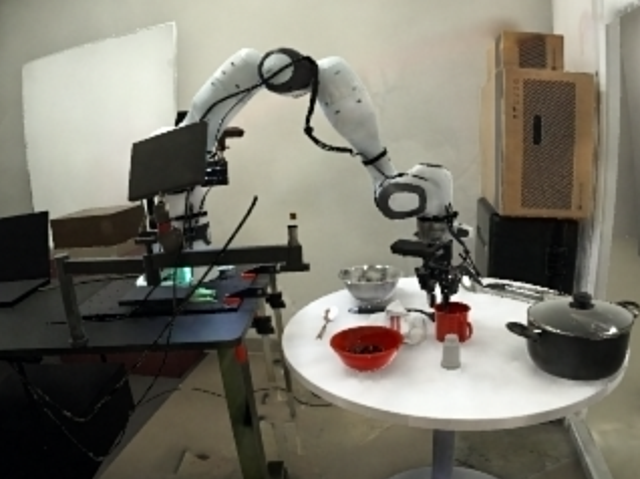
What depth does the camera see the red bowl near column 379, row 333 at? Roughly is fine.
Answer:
I'd say 4 feet.
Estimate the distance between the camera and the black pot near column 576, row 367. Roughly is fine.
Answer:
Estimated at 3 feet.
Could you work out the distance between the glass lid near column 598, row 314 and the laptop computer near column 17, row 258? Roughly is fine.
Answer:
I'd say 6 feet.
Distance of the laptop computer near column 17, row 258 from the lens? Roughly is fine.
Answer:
It's 5 feet away.
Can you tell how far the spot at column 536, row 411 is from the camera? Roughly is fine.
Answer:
It's roughly 3 feet from the lens.
